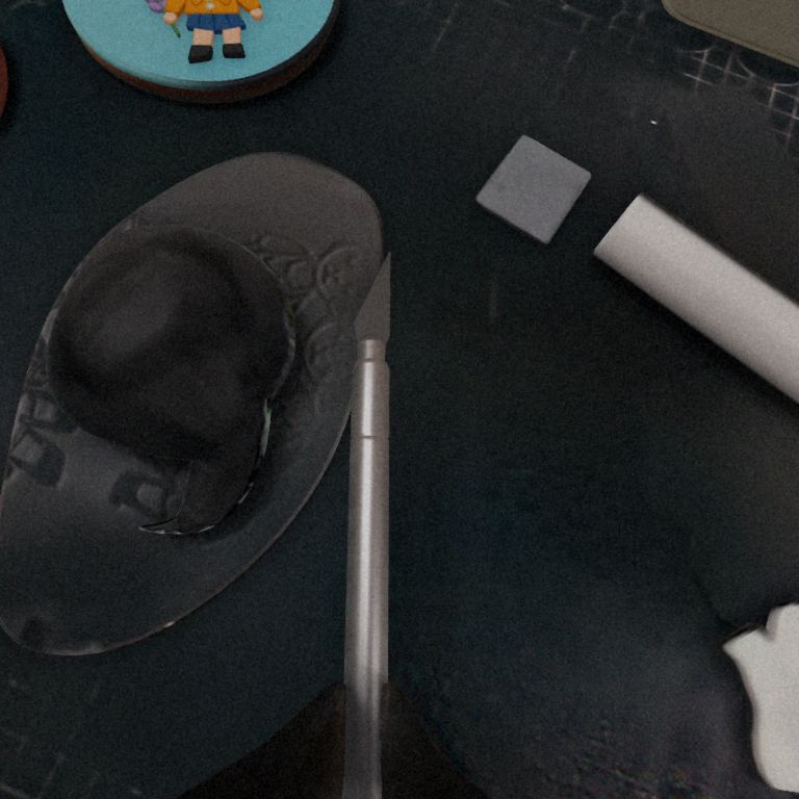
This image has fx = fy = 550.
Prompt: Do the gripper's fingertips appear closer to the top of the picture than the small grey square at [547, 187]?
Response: no

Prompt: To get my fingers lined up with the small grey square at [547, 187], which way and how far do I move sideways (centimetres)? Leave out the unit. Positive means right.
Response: 6.0

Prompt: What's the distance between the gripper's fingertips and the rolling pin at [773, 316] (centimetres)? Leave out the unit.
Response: 15.8

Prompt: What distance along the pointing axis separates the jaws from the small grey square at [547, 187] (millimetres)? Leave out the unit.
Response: 144

